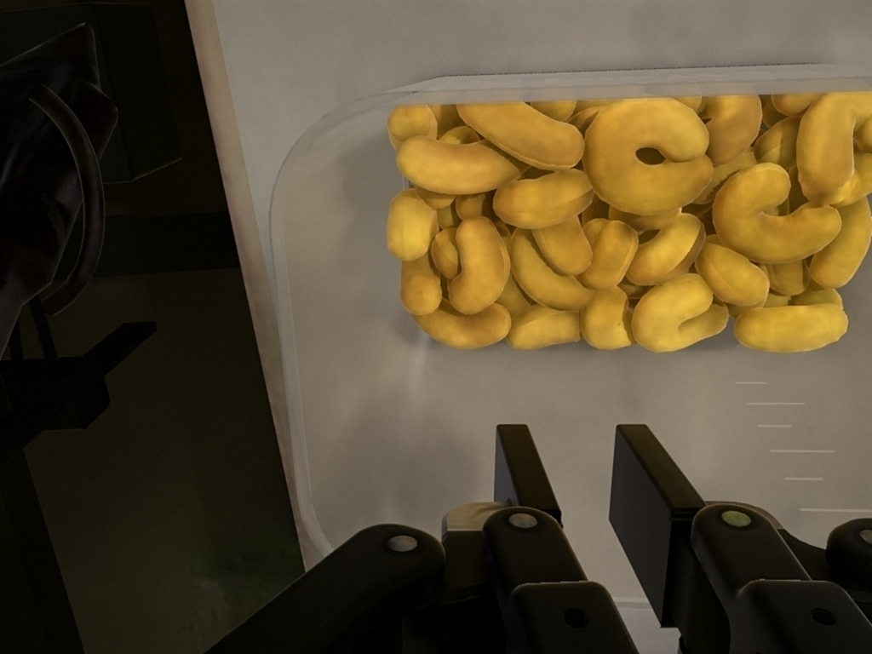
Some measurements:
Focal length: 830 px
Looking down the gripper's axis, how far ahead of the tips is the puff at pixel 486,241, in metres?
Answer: 0.09 metres
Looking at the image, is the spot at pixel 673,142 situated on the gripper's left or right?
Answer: Right
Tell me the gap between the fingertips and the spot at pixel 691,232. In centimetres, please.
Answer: 11 centimetres
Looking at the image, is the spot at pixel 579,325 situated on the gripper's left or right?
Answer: Right
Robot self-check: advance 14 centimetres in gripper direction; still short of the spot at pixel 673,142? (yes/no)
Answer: No
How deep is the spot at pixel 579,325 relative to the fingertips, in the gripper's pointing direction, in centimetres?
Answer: 10 centimetres
